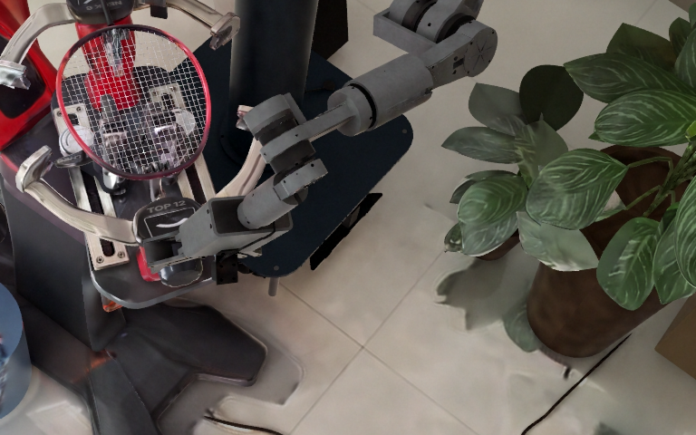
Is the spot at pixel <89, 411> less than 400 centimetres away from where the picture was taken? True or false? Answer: True
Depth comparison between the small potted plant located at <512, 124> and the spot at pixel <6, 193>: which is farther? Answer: The small potted plant located at <512, 124>
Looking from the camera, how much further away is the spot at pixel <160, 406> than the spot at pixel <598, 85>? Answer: About 55 centimetres
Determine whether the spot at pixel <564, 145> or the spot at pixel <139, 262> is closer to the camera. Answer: The spot at pixel <139, 262>
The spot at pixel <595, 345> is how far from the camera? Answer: About 243 centimetres
